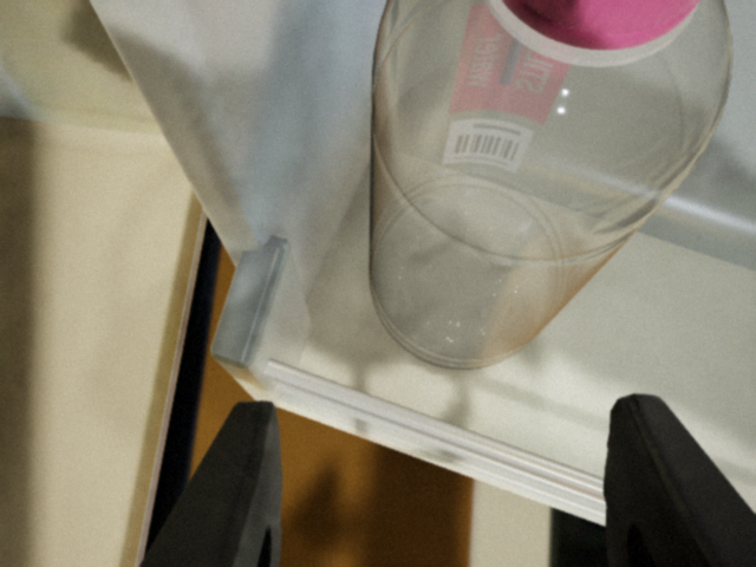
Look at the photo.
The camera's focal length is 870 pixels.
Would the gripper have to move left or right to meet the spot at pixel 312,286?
left
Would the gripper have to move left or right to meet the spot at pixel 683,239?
right
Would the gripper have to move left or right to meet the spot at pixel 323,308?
left
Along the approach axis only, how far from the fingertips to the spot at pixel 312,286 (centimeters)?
14
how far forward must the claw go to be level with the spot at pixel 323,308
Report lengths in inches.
5
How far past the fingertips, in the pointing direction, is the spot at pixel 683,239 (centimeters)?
16
